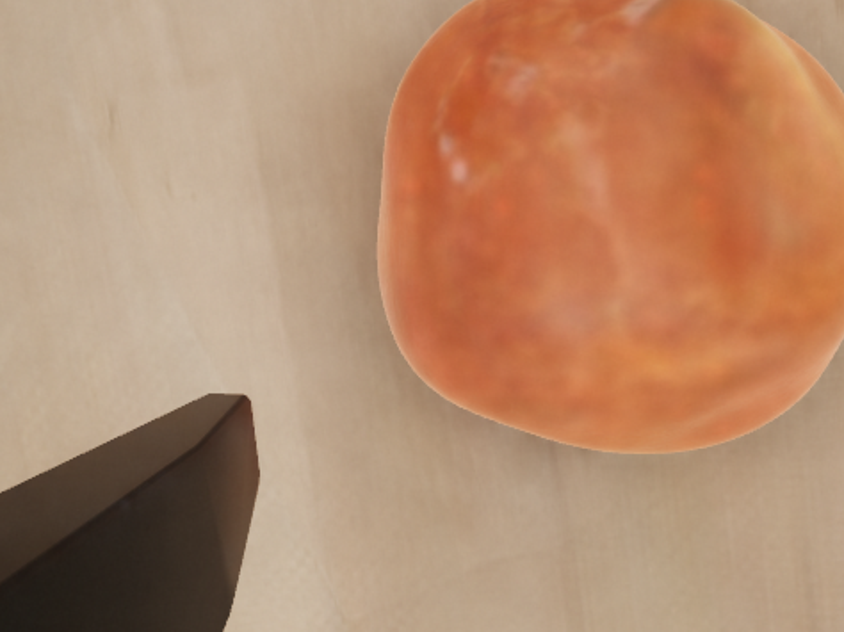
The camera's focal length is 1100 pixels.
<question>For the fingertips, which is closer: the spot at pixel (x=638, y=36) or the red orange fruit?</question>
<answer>red orange fruit</answer>
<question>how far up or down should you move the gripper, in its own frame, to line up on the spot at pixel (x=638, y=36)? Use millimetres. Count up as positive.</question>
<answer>35</answer>
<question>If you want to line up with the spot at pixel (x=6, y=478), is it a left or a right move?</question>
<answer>left</answer>
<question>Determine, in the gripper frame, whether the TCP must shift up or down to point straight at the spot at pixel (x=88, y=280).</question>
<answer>down</answer>
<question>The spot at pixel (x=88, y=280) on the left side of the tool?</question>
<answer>Yes.</answer>
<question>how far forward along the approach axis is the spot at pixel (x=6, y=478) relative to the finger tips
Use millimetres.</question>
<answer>82</answer>
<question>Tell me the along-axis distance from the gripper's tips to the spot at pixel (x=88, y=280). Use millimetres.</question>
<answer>94</answer>
